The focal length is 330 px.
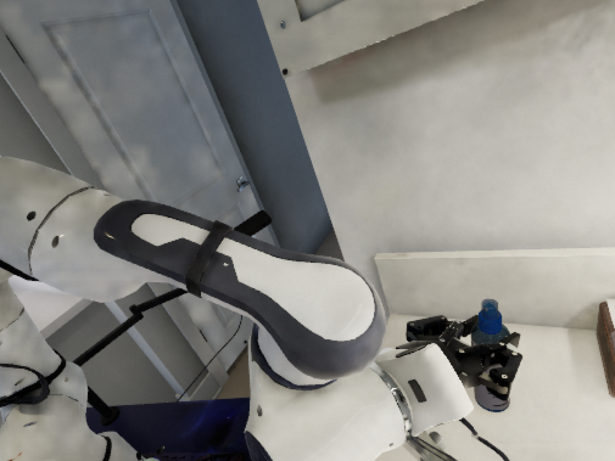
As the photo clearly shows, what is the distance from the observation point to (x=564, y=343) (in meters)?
0.562

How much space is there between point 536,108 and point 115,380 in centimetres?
183.0

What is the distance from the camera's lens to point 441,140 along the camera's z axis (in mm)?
531

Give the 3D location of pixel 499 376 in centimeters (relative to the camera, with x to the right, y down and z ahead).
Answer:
(20.6, 15.8, 35.8)

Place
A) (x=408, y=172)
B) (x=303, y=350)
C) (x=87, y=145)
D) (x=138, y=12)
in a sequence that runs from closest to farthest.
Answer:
(x=303, y=350)
(x=408, y=172)
(x=87, y=145)
(x=138, y=12)

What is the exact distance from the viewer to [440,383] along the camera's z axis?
29.1 cm

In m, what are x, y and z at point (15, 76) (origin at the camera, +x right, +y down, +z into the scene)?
(-1.051, -0.552, 1.180)

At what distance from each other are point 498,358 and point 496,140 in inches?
11.89

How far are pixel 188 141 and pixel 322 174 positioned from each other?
1.394 m

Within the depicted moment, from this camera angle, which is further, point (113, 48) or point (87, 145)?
point (113, 48)

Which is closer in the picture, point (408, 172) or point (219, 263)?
point (219, 263)

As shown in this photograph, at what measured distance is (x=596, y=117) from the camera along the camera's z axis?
443 mm

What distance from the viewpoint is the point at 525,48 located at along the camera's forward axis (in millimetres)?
436

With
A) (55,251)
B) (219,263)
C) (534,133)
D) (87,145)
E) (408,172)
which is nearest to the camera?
(219,263)

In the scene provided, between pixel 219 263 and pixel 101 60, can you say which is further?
pixel 101 60

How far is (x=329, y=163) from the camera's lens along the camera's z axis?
63.2 centimetres

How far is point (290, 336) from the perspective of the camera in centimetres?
24.1

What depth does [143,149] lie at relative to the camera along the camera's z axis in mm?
1592

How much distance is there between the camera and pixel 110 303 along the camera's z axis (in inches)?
57.58

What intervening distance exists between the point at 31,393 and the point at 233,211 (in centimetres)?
164.0

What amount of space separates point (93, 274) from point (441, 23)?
0.504 meters

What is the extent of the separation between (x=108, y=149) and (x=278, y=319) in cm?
154.4

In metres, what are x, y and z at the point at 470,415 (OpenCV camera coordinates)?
(0.249, 0.285, 0.504)
